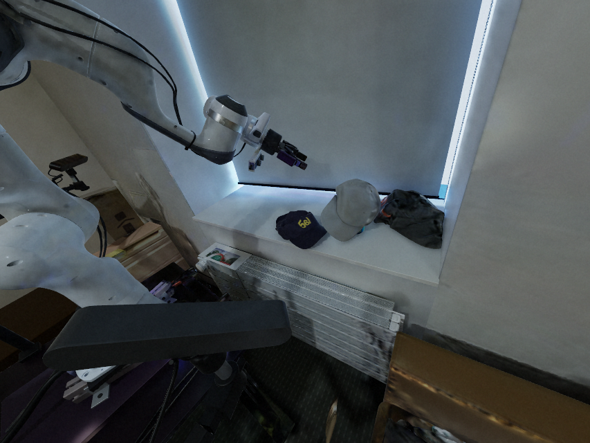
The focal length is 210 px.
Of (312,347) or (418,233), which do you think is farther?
(312,347)

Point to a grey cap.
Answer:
(346,222)

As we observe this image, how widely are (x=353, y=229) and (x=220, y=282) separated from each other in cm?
90.0

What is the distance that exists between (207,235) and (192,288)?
534mm

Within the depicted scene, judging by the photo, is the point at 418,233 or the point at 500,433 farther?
the point at 418,233

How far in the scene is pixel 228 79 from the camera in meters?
1.050

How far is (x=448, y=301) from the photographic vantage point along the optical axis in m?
0.607

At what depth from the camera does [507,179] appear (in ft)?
1.206

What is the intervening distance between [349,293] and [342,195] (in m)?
0.390

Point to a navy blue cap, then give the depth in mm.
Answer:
[306, 223], 861 mm

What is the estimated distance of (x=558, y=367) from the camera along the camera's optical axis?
1.715 ft

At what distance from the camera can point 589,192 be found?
31.2 centimetres

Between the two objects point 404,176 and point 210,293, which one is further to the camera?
point 404,176

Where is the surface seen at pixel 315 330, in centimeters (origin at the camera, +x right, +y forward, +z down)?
(10.3, 95.9, 50.7)

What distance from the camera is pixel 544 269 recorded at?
1.354ft

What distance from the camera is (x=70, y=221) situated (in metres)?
0.487

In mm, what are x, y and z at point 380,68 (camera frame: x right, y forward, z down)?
(310, 703, -546)

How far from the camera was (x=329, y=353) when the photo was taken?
3.348 ft

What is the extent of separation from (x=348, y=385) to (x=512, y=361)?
0.734 meters
